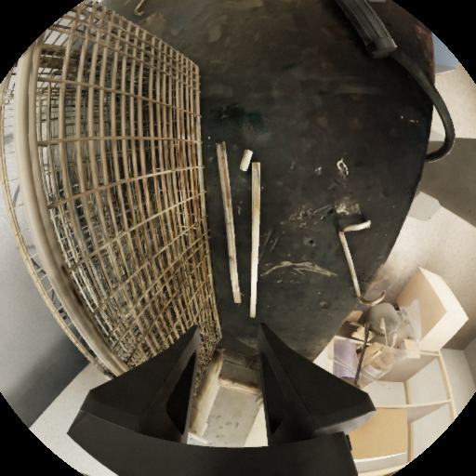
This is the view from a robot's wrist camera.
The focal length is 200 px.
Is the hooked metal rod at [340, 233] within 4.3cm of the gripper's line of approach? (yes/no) no
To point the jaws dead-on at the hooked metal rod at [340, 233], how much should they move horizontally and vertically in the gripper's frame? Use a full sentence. The alignment correction needed for the hooked metal rod at [340, 233] in the end effector's frame is 9.4cm to the right and 4.3cm up.
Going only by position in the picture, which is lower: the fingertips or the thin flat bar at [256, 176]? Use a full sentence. In the picture, the fingertips appear lower than the thin flat bar at [256, 176].
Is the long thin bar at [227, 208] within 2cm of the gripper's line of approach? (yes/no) no
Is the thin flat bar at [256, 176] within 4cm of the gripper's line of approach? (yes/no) no
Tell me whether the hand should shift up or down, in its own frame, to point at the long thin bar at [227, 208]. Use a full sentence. In gripper coordinates, the vertical direction toward the long thin bar at [227, 208] is up.
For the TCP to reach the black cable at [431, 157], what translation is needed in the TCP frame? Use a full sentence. In gripper coordinates, the offset from the fingertips to the black cable at [431, 157] is 21.7cm to the right, 13.1cm up and 5.5cm forward.
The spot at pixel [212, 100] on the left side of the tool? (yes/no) yes
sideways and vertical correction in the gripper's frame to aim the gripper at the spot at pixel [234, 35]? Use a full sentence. The in-plane displacement from the gripper axis to the spot at pixel [234, 35] amounts to 0.3cm to the right and 22.6cm up.
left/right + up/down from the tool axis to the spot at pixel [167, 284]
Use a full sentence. You point straight at the spot at pixel [167, 284] after moving 4.6cm to the left and 1.0cm up.
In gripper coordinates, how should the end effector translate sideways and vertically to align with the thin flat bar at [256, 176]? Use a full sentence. To line the gripper up with the thin flat bar at [256, 176] in its own frame, it should move 2.2cm to the right and 8.7cm up.
